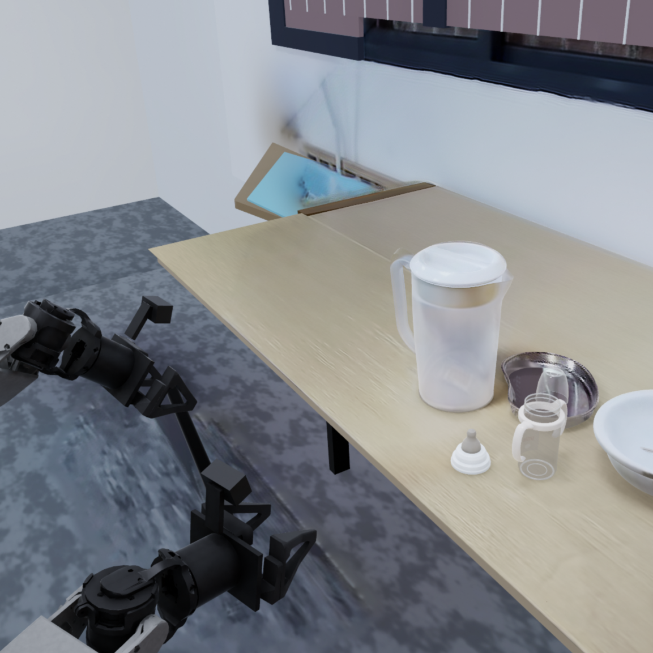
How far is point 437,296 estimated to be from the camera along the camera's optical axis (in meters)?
1.055

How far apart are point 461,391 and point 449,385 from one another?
19 millimetres

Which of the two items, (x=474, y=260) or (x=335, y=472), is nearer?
(x=474, y=260)

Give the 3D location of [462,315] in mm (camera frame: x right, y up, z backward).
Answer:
(184, 15, -1057)

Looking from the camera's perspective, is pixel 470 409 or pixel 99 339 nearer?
pixel 99 339

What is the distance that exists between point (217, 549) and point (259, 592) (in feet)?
0.195

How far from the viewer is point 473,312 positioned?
1057mm

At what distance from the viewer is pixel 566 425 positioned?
1076 mm

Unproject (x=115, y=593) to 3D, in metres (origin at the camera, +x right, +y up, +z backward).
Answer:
(-0.182, -0.231, -0.673)

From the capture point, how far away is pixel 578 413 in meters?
1.113

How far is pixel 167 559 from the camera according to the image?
713 millimetres

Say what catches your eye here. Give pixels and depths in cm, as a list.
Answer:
- translucent plastic jug (455,336): 107.4 cm
- white collar (465,461): 100.6 cm
- clear handled container (534,447): 96.6 cm

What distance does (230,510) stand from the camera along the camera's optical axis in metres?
0.832

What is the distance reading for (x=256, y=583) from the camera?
2.478 feet

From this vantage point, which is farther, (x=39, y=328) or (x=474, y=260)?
(x=474, y=260)

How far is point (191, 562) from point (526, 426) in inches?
17.15

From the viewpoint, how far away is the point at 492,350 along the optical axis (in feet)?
3.635

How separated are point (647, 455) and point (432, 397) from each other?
29.7cm
